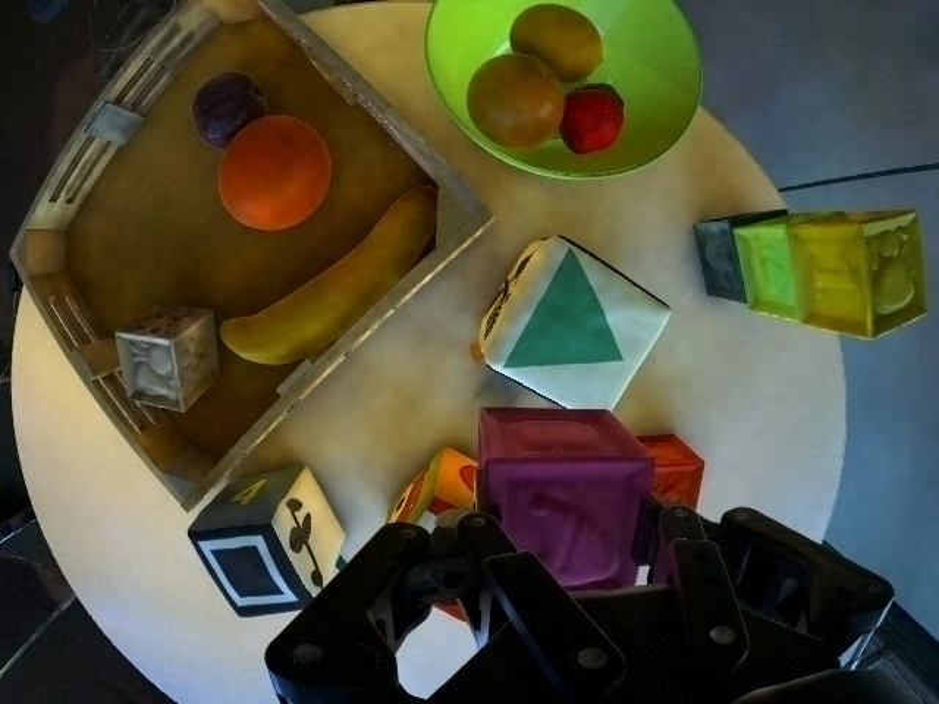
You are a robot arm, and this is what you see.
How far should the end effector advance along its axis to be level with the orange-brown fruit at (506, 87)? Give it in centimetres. 8.1
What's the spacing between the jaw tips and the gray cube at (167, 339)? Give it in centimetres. 23.7
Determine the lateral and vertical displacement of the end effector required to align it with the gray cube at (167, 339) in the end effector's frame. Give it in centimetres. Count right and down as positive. (-21.6, -4.8)
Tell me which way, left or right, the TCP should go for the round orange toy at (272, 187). left
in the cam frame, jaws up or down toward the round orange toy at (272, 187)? up
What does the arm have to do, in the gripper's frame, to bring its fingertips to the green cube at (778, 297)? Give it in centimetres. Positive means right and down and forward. (14.8, -7.5, 6.5)
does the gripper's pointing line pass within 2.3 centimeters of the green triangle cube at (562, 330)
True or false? False.
